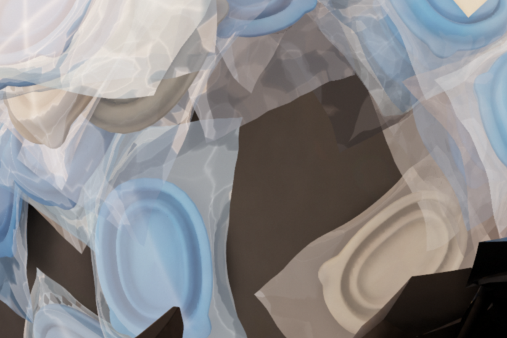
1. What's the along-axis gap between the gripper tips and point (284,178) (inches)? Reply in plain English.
Ignoring sideways offset, point (284,178) is ahead of the fingertips along the gripper's pointing direction by 4.9 in.
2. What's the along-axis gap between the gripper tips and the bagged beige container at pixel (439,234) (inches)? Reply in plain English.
Ignoring sideways offset, the bagged beige container at pixel (439,234) is ahead of the fingertips along the gripper's pointing direction by 3.6 in.
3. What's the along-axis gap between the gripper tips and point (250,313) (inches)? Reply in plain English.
Ignoring sideways offset, point (250,313) is ahead of the fingertips along the gripper's pointing direction by 3.3 in.
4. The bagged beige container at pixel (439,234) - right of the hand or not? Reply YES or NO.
YES.
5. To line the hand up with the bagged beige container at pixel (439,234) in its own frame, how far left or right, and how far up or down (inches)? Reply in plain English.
To center the bagged beige container at pixel (439,234) on the tool axis, the gripper moves 5.2 in right and 0.7 in down.
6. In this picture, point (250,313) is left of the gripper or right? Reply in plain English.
With respect to the fingers, point (250,313) is located on the left.
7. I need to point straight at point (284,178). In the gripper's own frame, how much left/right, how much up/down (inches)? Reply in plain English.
The alignment correction needed for point (284,178) in the gripper's frame is 0.1 in right and 0.8 in up.
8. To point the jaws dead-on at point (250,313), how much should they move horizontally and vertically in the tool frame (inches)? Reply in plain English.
To center point (250,313) on the tool axis, the gripper moves 0.9 in left and 3.2 in down.
